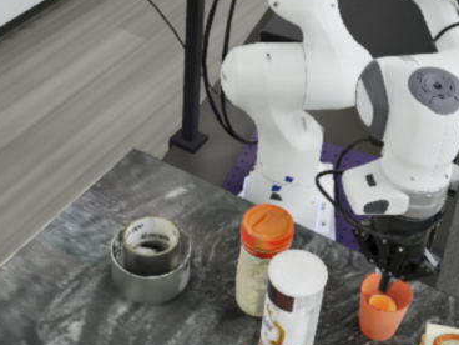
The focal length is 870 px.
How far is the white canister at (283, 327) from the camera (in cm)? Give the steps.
Real size ≈ 7.4 cm
Opposite edges: (262, 323), (315, 333)
Size in pixels = sqrt((315 - 262)^2 + (333 - 323)^2) = 54 px
Depth = focal length * real size / size in pixels = 870 * 7.4 / 54 = 119.2 cm
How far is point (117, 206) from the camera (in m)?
1.45
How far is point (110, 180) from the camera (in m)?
1.49
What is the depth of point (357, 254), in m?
1.42
